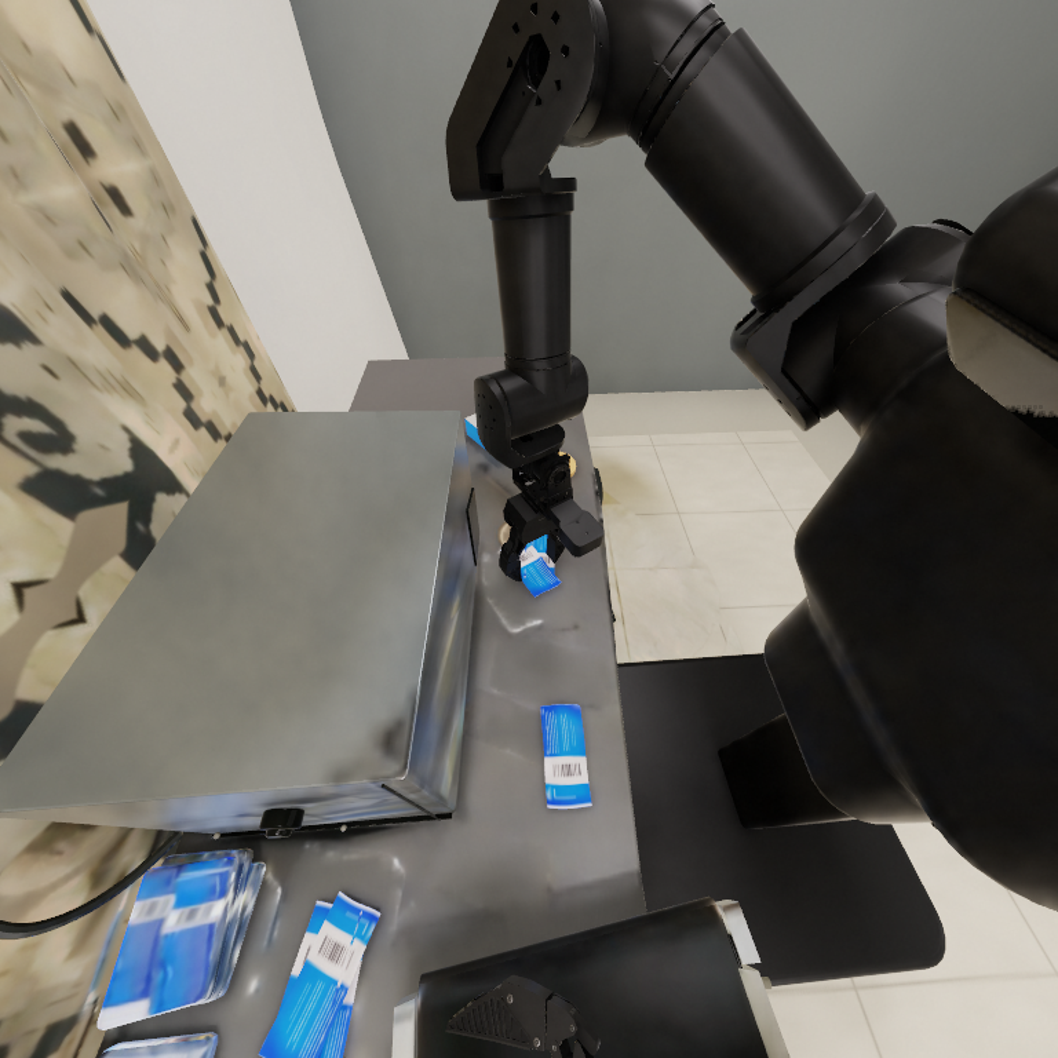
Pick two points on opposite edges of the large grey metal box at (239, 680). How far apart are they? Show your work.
Real span ≈ 49.4 cm
Opposite edges: (239, 424), (239, 836)
Apparent span = 836 - 424 = 412 px
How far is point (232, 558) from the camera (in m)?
0.416
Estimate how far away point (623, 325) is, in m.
2.087
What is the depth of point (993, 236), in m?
0.131
